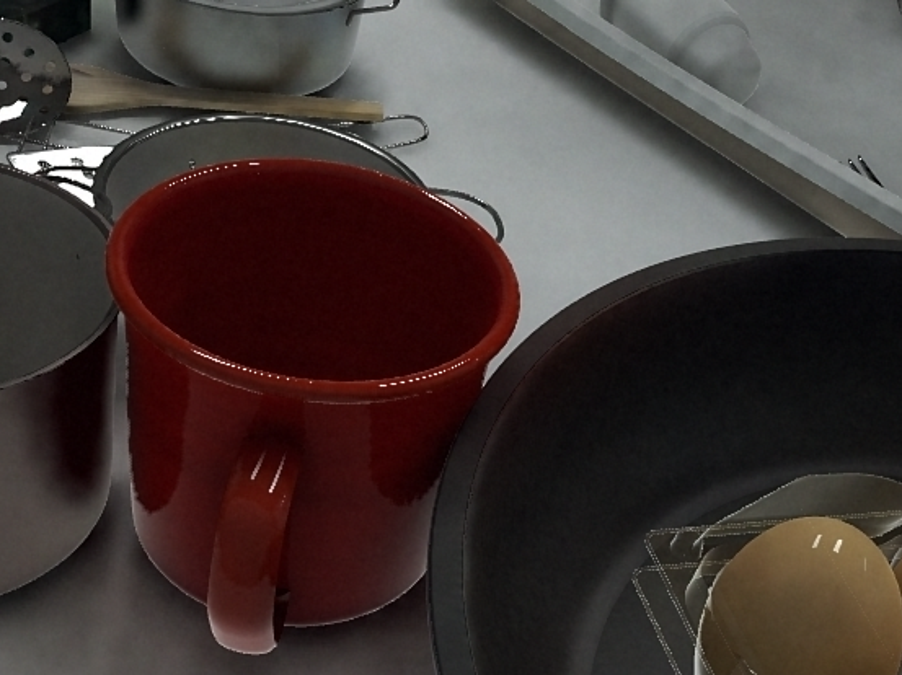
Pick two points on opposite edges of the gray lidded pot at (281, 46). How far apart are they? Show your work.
Real size ≈ 8.3 cm
Edges: (126, 48), (355, 48)
Apparent size = 355 - 126 = 229 px
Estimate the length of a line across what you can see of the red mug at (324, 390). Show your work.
Real size ≈ 11.2 cm
Edges: (298, 158), (351, 619)
Apparent size = √((351 - 298)² + (619 - 158)²) = 464 px
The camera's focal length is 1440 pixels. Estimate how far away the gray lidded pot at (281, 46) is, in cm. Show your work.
Distance = focal length × real size / apparent size = 1440 × 8.3 / 229 = 52.2 cm
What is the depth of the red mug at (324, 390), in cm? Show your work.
Distance = focal length × real size / apparent size = 1440 × 11.2 / 464 = 34.8 cm
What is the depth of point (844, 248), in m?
0.412
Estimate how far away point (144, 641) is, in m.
0.334
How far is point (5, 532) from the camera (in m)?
0.317
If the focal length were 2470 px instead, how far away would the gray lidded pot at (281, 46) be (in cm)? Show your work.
Distance = focal length × real size / apparent size = 2470 × 8.3 / 229 = 89.5 cm
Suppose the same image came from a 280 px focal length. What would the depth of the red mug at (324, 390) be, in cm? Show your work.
Distance = focal length × real size / apparent size = 280 × 11.2 / 464 = 6.8 cm
